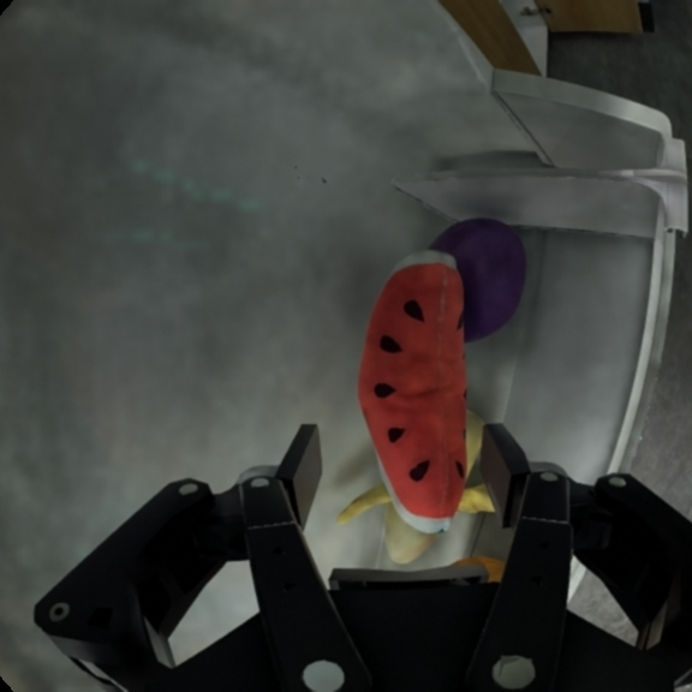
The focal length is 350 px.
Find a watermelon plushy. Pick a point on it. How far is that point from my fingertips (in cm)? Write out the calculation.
Where the fingertips would meet: at (402, 444), depth: about 13.3 cm
Watermelon plushy: at (401, 397), depth: about 16.1 cm
Ahead = object depth - fingertip depth = 16.1 - 13.3 = 2.8 cm
Right of the fingertips: about 0.0 cm
Down from the fingertips: about -1.4 cm
Straight-line distance = sqrt(ahead^2 + right^2 + down^2) = sqrt(2.8^2 + 0.0^2 + (-1.4)^2) = 3.1 cm
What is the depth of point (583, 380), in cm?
19.8
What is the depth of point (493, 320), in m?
0.188
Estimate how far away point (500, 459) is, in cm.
10.2
